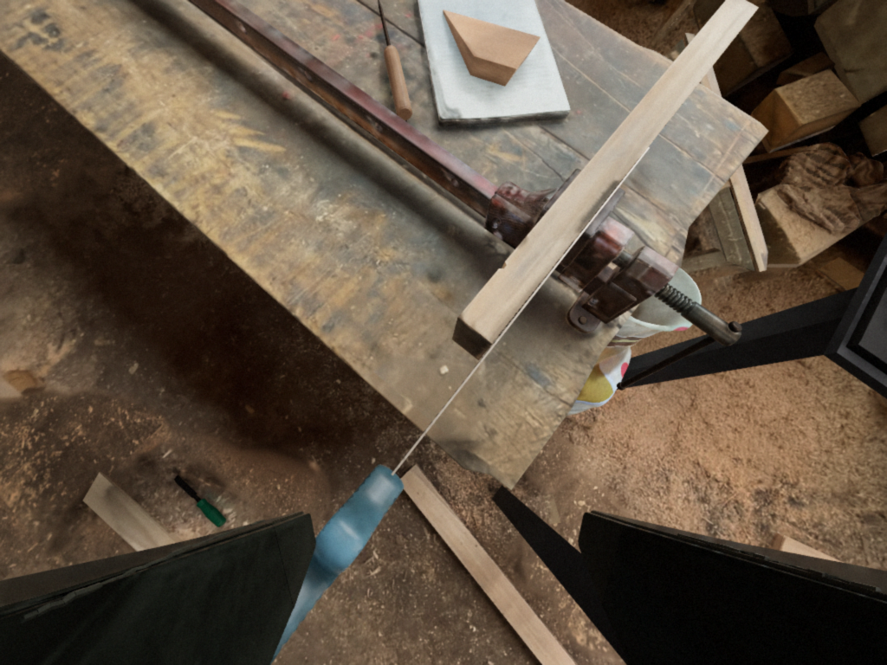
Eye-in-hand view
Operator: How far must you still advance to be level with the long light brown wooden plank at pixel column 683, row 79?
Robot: About 27 cm.
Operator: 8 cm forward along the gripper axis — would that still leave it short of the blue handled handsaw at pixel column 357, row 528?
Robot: No.
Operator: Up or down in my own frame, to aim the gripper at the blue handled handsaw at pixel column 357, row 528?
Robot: Move the gripper down.
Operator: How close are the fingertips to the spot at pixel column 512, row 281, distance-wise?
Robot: I estimate 17 cm.
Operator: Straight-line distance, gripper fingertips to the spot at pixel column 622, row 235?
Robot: About 26 cm from the spot at pixel column 622, row 235.
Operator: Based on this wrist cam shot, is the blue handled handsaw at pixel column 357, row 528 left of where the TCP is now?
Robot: Yes.
